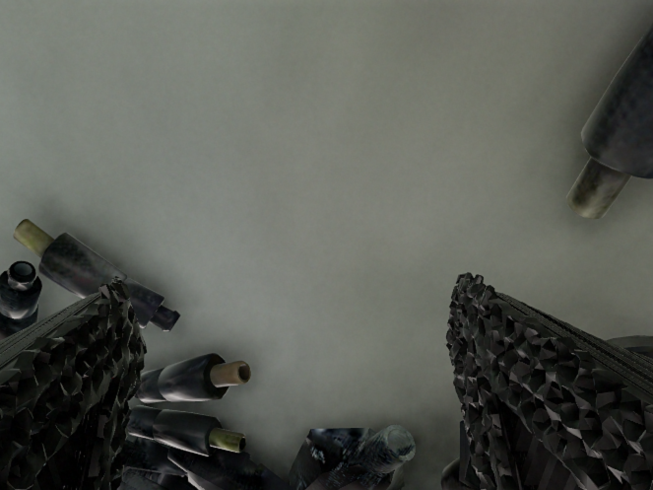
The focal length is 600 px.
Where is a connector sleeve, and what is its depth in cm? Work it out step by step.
Position in the image: (144, 419)
Edges: (182, 449), (192, 412)
Size in the image = √((192 - 182)² + (449 - 412)²) = 38 px
True size ≈ 1.7 cm
Distance from the camera = focal length · true size / size in the image = 600 · 1.7 / 38 = 26.8 cm
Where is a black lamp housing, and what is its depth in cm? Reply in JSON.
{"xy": [350, 469], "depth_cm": 23.7}
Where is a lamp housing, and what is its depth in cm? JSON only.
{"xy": [220, 471], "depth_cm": 27.8}
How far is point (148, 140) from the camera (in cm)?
18.9
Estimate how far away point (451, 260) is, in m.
0.18
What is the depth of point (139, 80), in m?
0.17
